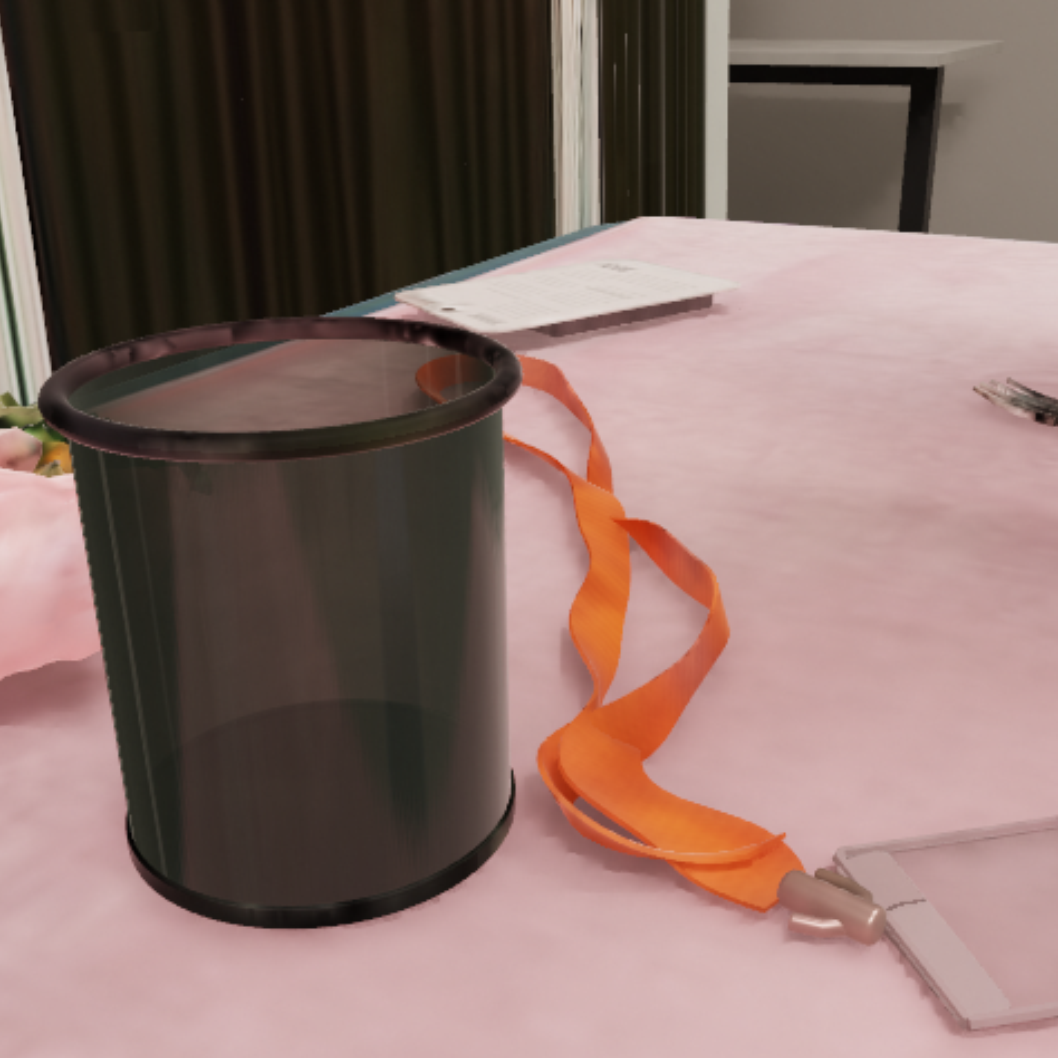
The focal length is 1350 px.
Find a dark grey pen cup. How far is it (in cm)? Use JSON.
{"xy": [380, 737], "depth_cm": 25.0}
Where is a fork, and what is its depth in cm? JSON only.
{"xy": [1025, 409], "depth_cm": 55.8}
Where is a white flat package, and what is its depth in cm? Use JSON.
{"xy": [539, 309], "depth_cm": 70.2}
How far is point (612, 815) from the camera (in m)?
0.277
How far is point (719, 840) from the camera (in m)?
0.280
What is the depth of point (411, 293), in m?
0.742
